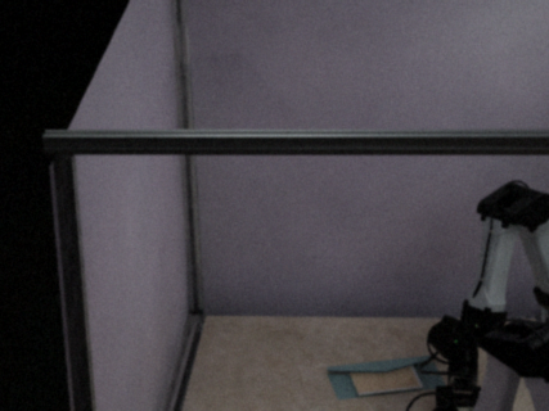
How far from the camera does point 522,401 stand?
13.965 ft

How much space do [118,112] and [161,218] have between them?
52.5cm

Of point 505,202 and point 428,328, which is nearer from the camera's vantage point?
point 505,202

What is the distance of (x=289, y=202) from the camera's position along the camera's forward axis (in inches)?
181.99

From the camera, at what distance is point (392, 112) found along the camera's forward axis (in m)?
4.520

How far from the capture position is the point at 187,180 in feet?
15.057

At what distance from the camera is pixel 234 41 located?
4.486 metres

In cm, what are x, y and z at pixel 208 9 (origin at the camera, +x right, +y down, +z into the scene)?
(-13.4, -40.1, 446.2)

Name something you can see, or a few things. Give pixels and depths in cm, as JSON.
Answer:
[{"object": "folded paper", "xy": [395, 384], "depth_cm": 432.4}, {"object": "blue envelope", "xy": [340, 385], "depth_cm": 434.0}]

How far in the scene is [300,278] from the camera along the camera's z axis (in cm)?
469.3

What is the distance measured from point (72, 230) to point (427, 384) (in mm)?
1240

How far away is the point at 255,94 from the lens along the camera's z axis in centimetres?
452.9

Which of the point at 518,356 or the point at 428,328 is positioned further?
the point at 428,328

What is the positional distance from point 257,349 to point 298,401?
23.9 cm

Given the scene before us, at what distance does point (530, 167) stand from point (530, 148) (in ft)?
4.526

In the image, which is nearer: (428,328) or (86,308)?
(86,308)

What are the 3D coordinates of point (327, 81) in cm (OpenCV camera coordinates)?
(10.9, -25.6, 450.4)

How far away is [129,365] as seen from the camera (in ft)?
12.992
